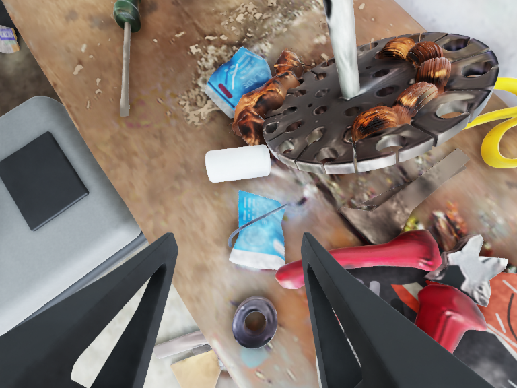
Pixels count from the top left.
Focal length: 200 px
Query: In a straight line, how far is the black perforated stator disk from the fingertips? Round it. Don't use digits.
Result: eleven centimetres
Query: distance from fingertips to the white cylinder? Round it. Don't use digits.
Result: seven centimetres
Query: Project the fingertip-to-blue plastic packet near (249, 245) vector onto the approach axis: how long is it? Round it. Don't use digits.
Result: four centimetres
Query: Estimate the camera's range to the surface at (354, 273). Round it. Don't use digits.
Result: seventeen centimetres
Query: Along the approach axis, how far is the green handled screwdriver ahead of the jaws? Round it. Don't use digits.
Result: nineteen centimetres
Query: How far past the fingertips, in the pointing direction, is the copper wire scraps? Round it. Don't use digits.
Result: twelve centimetres
